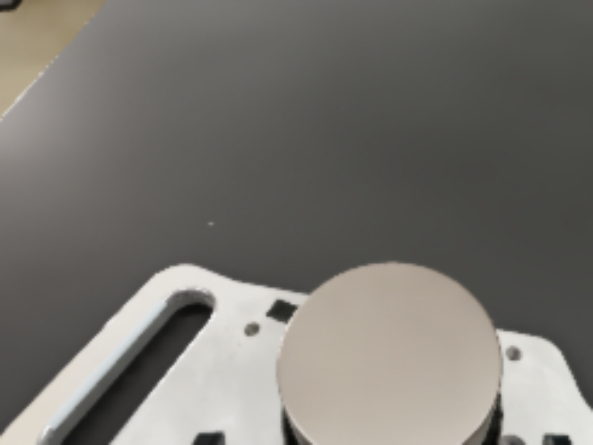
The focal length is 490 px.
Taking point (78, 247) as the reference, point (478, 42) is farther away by 116 millimeters.
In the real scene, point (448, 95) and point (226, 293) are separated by 267 millimeters, point to point.
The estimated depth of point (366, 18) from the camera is 542 millimeters.
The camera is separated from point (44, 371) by 299 millimeters.
